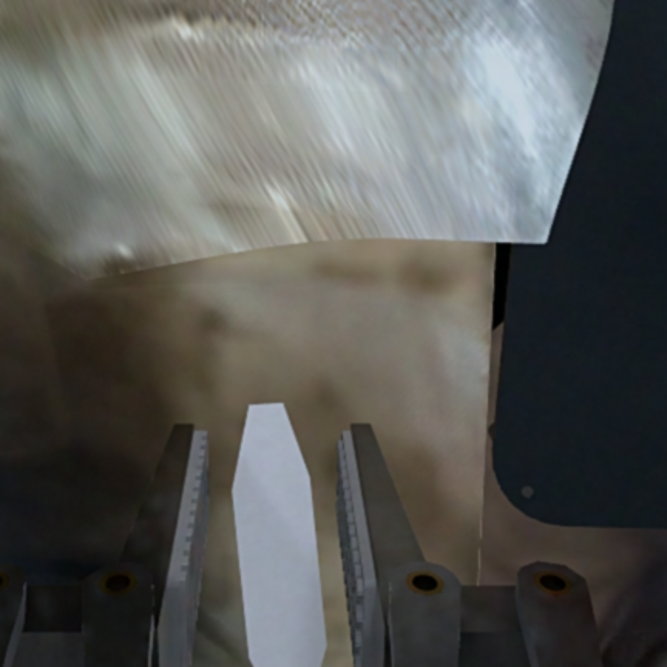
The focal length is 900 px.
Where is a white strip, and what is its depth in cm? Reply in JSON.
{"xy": [270, 559], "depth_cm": 22.1}
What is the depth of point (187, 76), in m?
0.16
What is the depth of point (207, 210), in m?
0.19
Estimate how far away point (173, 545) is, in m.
0.16
